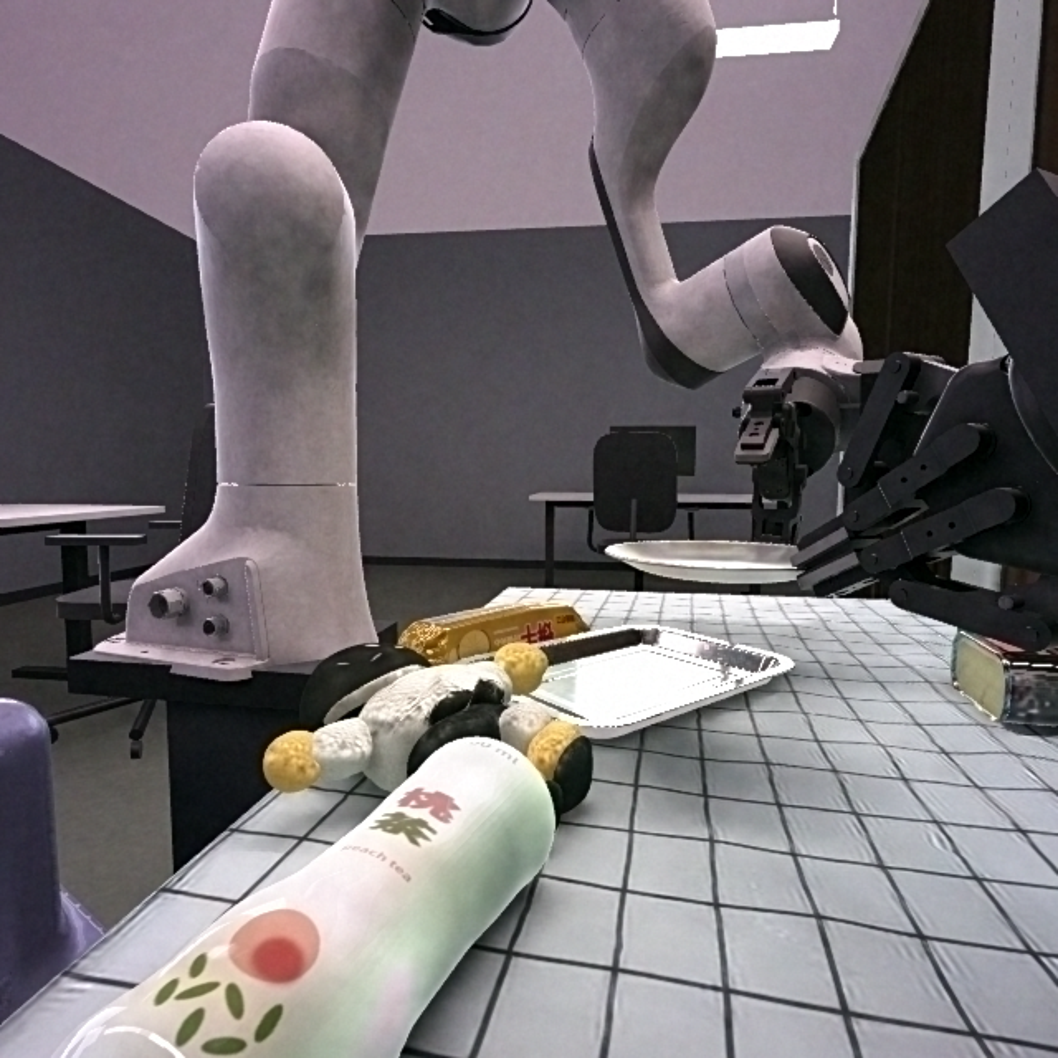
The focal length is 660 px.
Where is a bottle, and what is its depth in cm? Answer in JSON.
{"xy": [329, 931], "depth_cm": 16.6}
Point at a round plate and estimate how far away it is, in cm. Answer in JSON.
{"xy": [703, 554], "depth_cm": 43.2}
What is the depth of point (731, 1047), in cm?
19.8
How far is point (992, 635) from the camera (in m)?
0.238
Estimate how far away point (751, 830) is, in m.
0.319
